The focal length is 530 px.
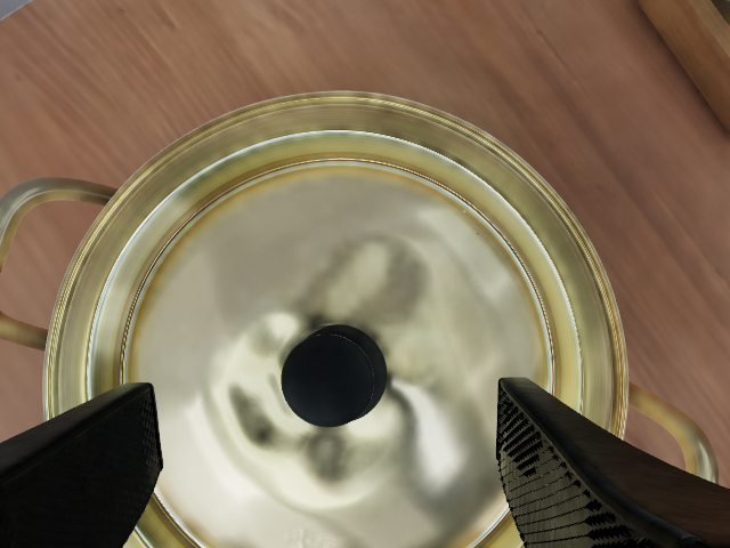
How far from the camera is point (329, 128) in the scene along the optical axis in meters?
0.161

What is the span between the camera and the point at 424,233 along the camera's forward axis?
160 mm

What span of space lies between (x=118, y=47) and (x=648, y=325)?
0.886ft

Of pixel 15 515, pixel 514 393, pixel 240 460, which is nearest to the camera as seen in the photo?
pixel 15 515

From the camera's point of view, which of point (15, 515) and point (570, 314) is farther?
point (570, 314)

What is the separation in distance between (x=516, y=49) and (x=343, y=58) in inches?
3.10

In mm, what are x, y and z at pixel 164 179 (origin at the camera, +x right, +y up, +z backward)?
(-61, 29, -160)

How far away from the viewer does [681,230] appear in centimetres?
23.1

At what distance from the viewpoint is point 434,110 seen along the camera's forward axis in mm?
159

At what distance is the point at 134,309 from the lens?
0.164 m

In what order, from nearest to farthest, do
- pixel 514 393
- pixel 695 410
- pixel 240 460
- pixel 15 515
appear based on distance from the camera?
pixel 15 515, pixel 514 393, pixel 240 460, pixel 695 410

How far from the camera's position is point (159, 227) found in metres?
0.163

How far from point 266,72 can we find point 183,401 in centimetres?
15.7

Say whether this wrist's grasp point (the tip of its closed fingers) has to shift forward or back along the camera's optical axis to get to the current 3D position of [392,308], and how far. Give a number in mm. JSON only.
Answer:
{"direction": "forward", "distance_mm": 35}

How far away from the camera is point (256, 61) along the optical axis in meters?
0.243

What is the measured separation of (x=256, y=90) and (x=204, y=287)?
0.122m

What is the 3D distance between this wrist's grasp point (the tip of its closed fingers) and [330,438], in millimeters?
35

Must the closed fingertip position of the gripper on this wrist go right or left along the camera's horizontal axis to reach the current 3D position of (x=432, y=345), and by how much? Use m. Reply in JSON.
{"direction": "right", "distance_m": 0.027}

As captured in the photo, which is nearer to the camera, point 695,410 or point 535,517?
point 535,517

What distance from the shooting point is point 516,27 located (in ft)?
0.794

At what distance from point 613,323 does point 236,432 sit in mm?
113

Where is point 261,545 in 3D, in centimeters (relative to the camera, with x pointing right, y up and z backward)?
(-3.0, -7.8, -15.3)

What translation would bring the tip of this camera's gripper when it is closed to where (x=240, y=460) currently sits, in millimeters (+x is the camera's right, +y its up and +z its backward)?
(-28, -21, -32)

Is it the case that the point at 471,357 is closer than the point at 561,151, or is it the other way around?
the point at 471,357

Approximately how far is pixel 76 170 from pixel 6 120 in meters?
0.042

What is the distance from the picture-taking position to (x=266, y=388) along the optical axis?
0.152 m

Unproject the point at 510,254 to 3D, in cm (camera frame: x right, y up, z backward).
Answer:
(4.5, 0.6, -16.4)
